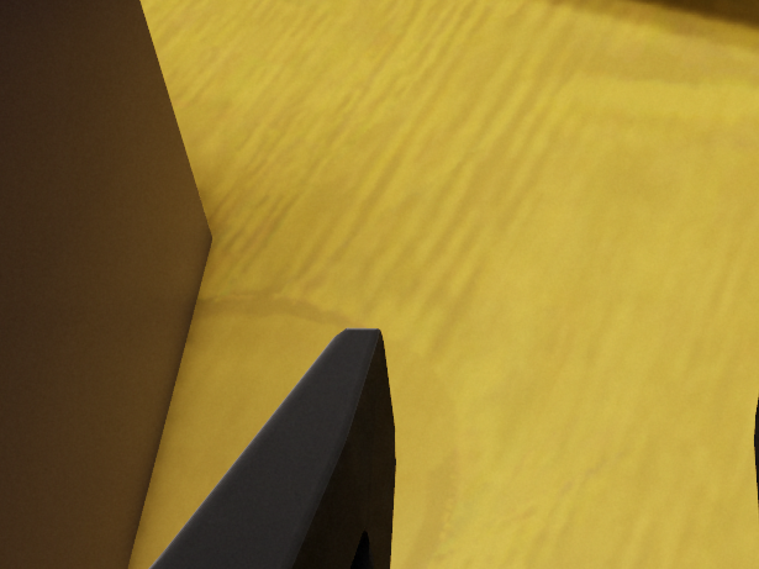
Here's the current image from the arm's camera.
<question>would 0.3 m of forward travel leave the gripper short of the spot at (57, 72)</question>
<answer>Nope.</answer>
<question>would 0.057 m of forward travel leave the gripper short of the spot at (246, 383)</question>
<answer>Yep.</answer>
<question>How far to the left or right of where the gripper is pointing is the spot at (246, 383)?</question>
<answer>Relative to the jaws, the side-to-side position of the spot at (246, 383) is 0.071 m to the left.</answer>
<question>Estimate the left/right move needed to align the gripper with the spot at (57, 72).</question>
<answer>To line the gripper up with the spot at (57, 72), it needs to move 0.087 m to the left.</answer>
